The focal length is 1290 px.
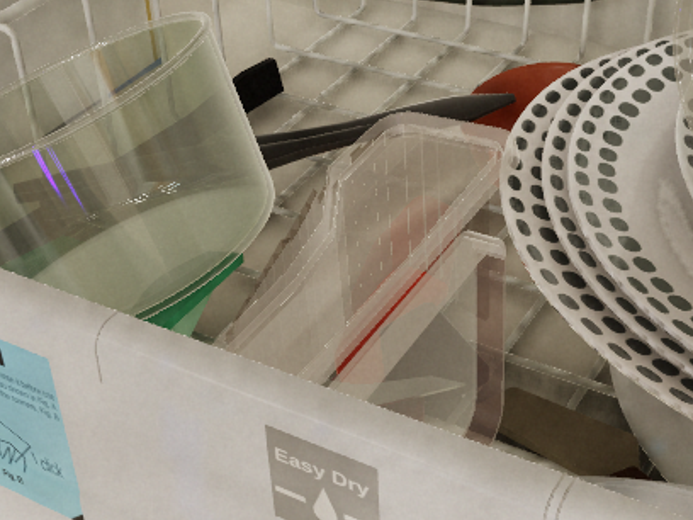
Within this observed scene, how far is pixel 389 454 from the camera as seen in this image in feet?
0.941

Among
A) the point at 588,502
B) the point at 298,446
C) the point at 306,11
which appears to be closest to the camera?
the point at 588,502

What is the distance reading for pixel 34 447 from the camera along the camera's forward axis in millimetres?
368

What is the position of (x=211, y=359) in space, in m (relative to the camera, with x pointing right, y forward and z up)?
(-0.033, 0.312, -0.024)

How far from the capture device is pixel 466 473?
278 millimetres

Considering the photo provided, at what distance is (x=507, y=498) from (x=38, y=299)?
5.38 inches

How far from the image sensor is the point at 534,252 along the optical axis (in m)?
0.420

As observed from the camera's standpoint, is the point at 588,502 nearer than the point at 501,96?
Yes

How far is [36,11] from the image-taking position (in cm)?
63.4

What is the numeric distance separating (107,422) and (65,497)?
1.72 inches

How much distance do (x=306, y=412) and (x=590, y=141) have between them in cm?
21.1

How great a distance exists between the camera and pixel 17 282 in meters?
0.343

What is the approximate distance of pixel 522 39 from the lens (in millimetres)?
714

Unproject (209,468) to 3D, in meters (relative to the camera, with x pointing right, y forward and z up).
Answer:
(-0.034, 0.326, -0.052)

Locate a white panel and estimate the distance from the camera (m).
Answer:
(282,515), 0.319 m

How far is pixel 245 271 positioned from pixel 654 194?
184 millimetres

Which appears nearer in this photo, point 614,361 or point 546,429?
point 614,361

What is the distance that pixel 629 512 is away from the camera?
26.4 centimetres
